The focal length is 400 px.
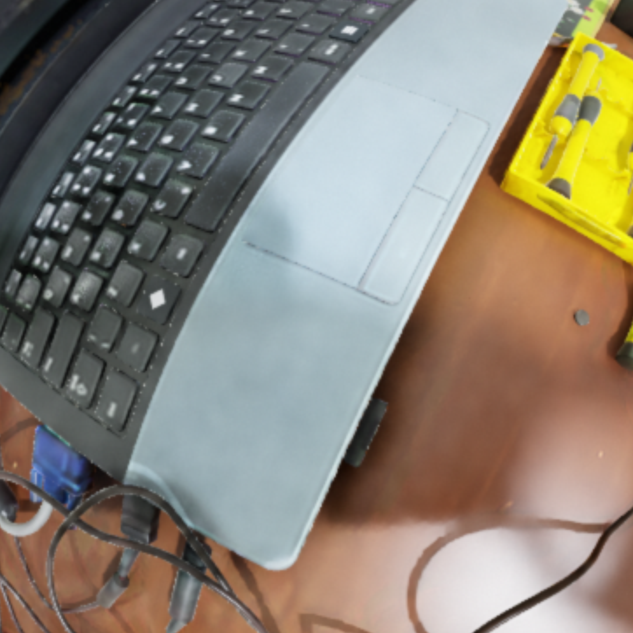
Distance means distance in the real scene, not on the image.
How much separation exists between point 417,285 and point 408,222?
0.024m

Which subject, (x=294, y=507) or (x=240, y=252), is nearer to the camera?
(x=294, y=507)

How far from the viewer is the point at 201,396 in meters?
0.136

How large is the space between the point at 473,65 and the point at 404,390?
15.2 centimetres

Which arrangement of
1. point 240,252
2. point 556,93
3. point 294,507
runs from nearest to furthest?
point 294,507 < point 240,252 < point 556,93

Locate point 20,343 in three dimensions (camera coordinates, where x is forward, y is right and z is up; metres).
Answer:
(0.158, -0.141, -0.004)

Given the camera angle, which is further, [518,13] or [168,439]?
[518,13]

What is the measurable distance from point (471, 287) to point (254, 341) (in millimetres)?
86

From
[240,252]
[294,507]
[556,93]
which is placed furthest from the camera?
[556,93]

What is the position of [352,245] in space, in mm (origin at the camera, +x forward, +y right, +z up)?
(140, 12, 25)

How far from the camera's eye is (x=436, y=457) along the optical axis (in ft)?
0.459

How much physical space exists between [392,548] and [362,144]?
0.517 feet

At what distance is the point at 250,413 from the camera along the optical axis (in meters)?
0.132

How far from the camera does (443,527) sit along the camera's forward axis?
133mm

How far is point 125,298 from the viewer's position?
0.493ft

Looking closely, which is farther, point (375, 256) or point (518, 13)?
point (518, 13)

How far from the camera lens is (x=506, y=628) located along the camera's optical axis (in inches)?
4.55

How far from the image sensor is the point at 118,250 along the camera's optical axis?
156 millimetres

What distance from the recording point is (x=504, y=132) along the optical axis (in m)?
0.170

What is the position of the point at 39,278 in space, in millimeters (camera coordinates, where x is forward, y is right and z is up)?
(165, -133, 24)

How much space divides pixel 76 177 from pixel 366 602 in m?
0.235

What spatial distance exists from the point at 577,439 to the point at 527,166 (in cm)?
12.4

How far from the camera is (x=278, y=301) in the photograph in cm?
14.0
